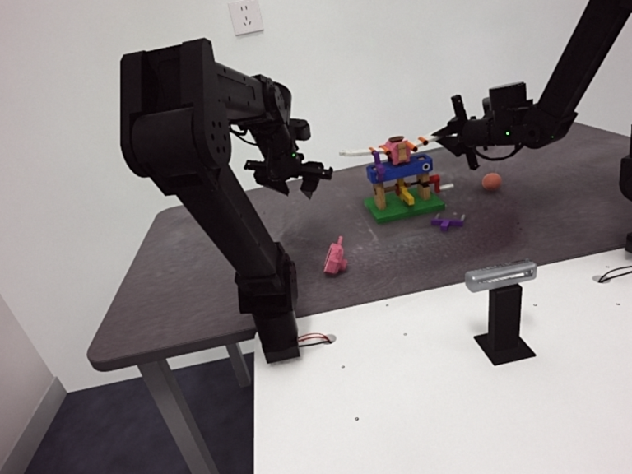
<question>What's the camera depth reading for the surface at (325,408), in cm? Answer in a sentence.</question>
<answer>It's about 54 cm away.</answer>
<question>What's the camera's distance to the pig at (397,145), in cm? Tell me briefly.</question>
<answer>About 93 cm from the camera.</answer>
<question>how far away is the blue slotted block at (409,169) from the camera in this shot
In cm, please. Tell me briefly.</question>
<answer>96 cm from the camera.</answer>
